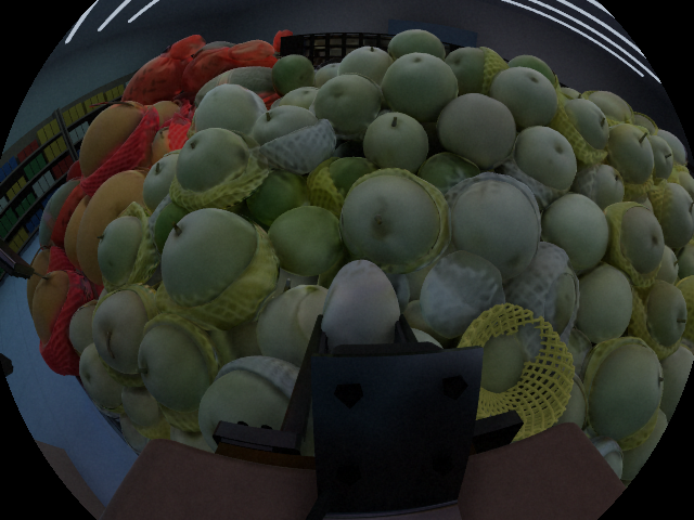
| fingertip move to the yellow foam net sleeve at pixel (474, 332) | right: 3 in; down: 1 in; forward: 1 in |
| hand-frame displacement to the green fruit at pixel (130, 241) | left: 10 in; up: 2 in; forward: 3 in |
